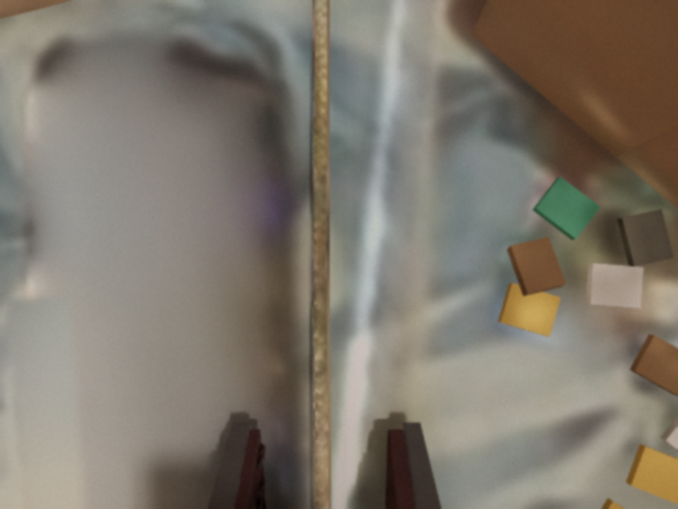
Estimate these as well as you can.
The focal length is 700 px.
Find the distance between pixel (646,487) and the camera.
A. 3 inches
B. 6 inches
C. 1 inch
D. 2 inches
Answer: B
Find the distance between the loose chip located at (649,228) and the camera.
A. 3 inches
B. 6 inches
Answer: B
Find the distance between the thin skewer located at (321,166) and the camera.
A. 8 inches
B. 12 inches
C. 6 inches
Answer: C
